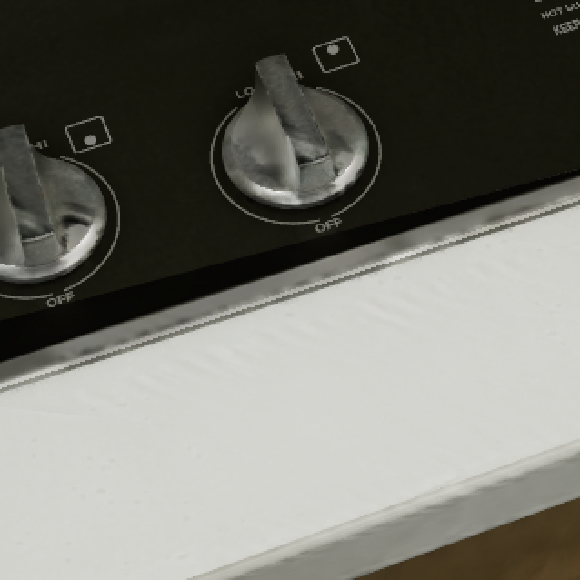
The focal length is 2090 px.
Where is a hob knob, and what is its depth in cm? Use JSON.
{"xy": [317, 148], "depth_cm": 57.1}
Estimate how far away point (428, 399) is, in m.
0.553
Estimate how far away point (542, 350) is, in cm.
55.9
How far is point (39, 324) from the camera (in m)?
0.570
